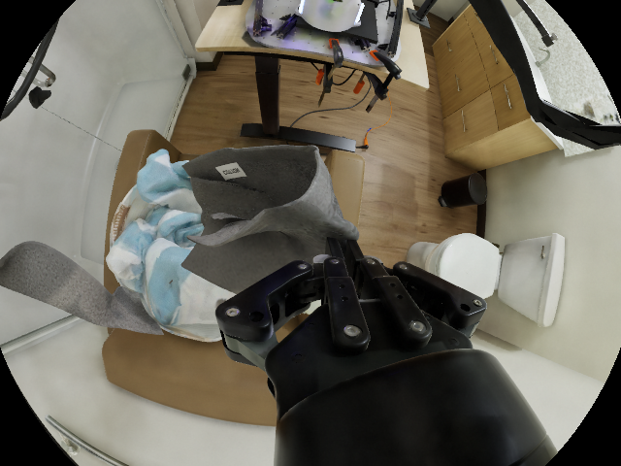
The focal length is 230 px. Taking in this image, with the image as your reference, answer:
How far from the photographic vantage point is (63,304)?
4.66 inches

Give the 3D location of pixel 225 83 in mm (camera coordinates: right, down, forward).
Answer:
(-565, -992, 1220)

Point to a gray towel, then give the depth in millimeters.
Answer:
(268, 222), 162 millimeters

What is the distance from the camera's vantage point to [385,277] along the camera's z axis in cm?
10.3

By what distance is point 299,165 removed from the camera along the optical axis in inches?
9.03

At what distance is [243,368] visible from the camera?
461 millimetres

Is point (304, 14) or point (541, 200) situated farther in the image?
point (541, 200)

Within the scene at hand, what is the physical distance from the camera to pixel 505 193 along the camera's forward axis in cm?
118.8

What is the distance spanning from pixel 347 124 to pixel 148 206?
1.225m

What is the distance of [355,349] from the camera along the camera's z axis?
66 millimetres

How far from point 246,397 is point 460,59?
2.260 metres

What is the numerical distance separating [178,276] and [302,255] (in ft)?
1.126

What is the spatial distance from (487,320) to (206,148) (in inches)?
86.29

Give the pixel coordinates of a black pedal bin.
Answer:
(460,196)

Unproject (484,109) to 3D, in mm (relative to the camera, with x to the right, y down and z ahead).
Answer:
(1091, -775, 983)

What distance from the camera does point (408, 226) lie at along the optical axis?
137.4 centimetres

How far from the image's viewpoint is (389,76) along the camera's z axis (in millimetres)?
496

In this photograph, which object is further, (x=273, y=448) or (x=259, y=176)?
(x=273, y=448)

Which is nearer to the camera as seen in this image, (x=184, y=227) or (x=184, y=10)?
(x=184, y=227)
